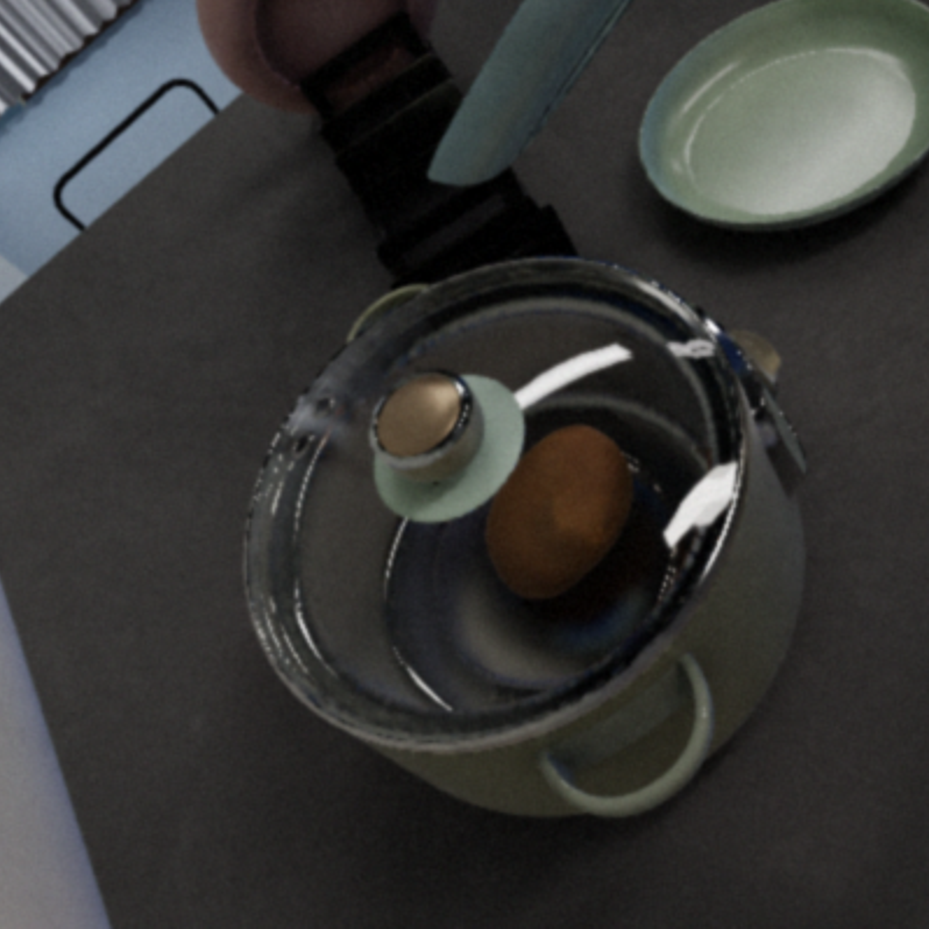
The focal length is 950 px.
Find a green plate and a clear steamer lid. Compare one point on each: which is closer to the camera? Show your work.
Green plate: at (881, 82), depth ≈ 60.5 cm
Clear steamer lid: at (539, 455), depth ≈ 37.9 cm
Compare the depths: 37.9 < 60.5
Closer: clear steamer lid
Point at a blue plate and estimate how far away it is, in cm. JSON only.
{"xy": [487, 136], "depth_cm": 38.2}
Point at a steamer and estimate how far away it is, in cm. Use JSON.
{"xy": [566, 764], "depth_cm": 37.2}
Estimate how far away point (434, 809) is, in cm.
49.9
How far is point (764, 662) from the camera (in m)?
0.410
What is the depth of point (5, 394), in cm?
87.1
